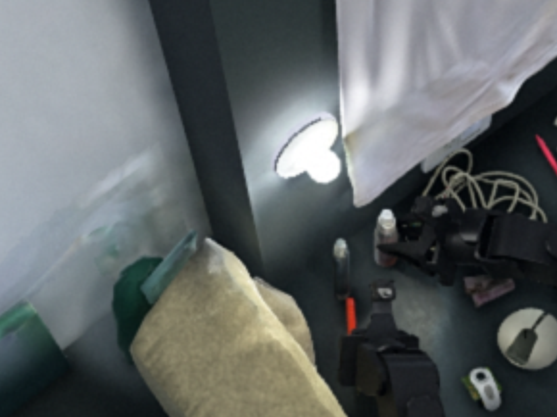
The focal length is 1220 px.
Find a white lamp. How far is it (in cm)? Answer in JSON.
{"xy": [310, 145], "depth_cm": 142.9}
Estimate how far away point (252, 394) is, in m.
1.40
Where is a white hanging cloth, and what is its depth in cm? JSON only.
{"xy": [473, 33], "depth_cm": 141.9}
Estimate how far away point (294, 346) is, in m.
1.41
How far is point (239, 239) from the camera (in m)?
1.66
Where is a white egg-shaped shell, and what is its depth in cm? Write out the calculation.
Location: (513, 337)
Opposite edges: (530, 309), (530, 368)
Apparent span = 368 - 309 = 59 px
Real span ≈ 7.7 cm
Distance from the camera = focal length × real span / apparent span = 1220 × 7.7 / 59 = 159.2 cm
